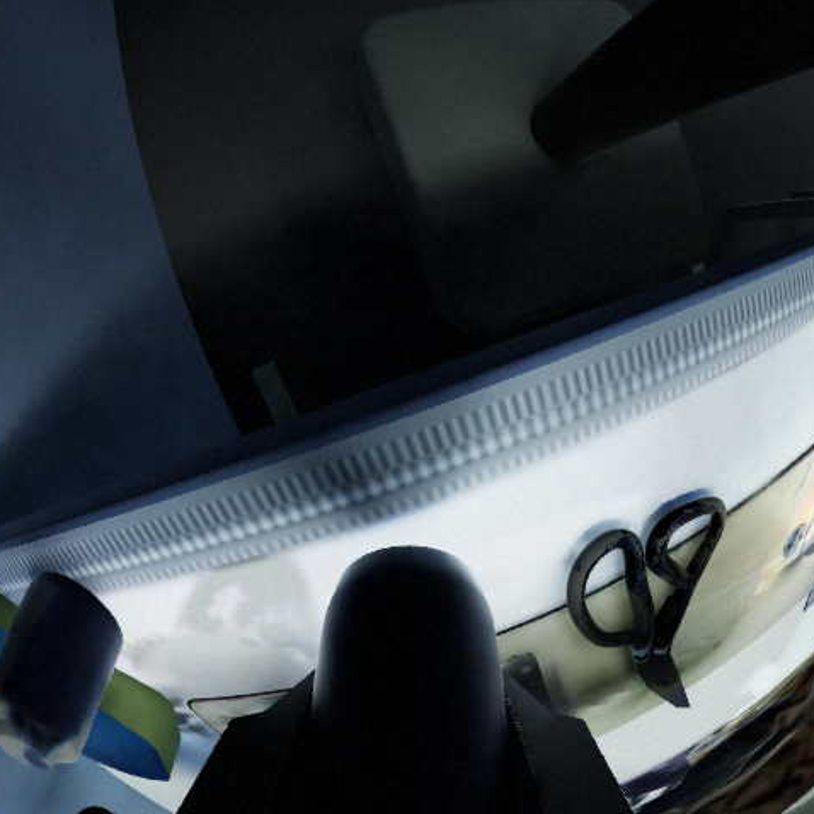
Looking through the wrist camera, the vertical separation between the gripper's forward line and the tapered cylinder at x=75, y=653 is 4.1 centimetres down.
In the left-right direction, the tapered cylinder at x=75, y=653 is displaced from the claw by 14.3 centimetres left.
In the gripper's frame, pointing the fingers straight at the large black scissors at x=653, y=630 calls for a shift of 13.1 centimetres right and 5.8 centimetres down.
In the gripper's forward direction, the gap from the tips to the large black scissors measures 8.8 centimetres.
